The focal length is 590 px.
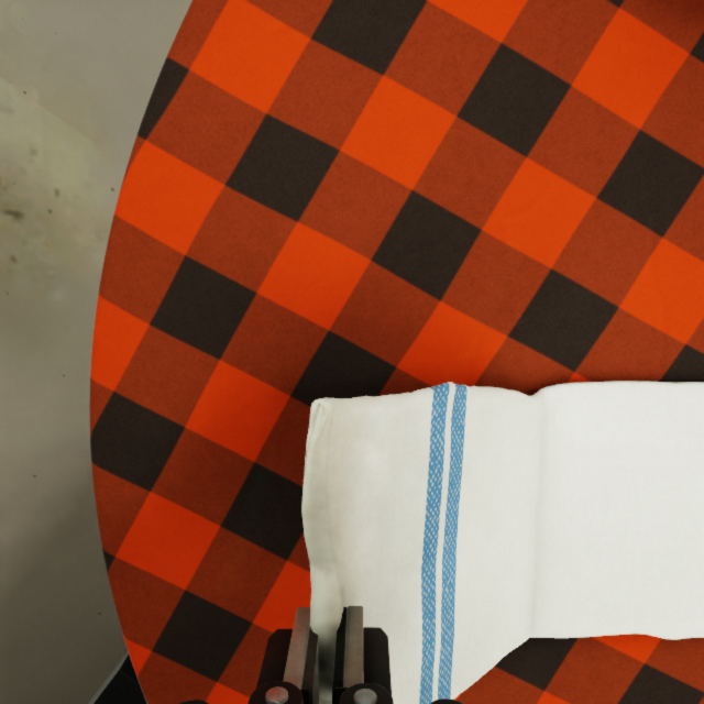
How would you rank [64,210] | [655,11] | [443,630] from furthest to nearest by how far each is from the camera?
[64,210]
[655,11]
[443,630]

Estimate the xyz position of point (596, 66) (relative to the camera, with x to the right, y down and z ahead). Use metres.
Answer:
(0.119, -0.139, 0.285)

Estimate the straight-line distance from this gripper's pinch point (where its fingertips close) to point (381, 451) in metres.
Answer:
0.062

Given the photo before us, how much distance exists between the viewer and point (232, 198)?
0.291 m

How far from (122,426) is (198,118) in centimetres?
16.0

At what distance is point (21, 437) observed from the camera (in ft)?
3.511

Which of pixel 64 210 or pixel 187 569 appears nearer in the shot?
pixel 187 569

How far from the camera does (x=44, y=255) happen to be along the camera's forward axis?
103.3cm

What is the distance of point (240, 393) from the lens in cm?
30.2

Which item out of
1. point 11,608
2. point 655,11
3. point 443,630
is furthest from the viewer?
point 11,608

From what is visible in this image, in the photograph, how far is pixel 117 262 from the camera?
0.294 meters

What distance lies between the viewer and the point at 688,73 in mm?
286

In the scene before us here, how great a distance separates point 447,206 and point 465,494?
0.140 m

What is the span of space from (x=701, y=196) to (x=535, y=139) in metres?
0.089

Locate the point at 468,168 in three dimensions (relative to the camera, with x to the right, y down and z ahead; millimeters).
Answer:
(57, -91, 290)

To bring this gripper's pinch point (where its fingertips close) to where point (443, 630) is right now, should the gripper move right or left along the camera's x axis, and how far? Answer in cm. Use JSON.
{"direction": "right", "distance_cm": 4.5}

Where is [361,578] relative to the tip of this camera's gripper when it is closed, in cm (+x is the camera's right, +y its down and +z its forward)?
(1.0, -1.4, 1.4)

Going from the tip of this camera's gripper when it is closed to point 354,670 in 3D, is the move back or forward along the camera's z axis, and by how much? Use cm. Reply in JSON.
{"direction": "back", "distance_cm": 3.1}

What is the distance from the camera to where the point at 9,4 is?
984 mm

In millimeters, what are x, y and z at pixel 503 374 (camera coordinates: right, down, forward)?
(78, 12, 303)

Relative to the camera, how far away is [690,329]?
0.301 m

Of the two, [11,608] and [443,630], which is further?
[11,608]

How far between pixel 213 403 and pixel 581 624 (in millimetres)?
225

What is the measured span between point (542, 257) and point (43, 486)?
1071 mm

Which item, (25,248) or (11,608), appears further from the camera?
(11,608)

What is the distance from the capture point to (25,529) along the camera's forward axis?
109.0cm

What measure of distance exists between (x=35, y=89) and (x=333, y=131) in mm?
951
